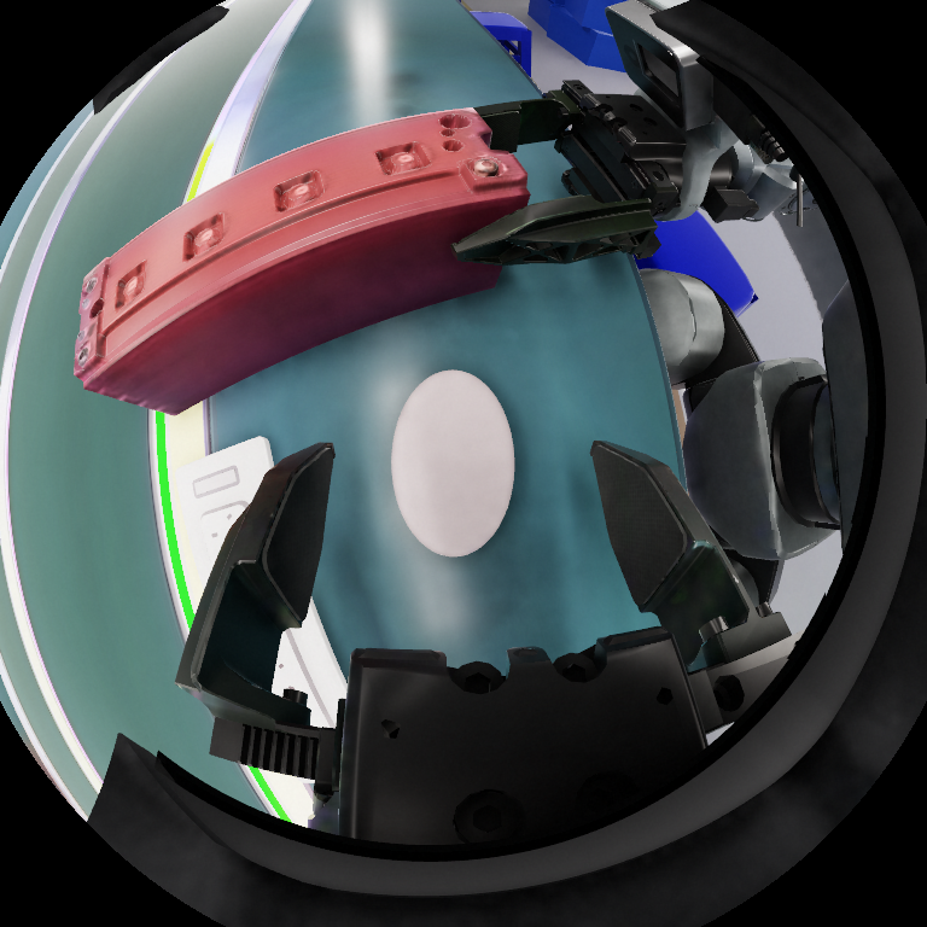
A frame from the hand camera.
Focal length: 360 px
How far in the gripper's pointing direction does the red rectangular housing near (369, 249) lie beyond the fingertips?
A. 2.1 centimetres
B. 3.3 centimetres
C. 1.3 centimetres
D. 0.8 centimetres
B.

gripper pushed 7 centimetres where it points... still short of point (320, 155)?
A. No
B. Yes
A.

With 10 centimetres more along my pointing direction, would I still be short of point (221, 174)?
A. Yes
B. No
A.

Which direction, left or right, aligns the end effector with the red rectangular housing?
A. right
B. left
B.

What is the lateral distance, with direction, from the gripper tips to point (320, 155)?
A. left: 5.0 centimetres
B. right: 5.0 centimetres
A.

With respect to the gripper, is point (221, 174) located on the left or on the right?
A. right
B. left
B.

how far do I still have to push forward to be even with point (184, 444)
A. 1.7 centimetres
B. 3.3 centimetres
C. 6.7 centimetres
B.

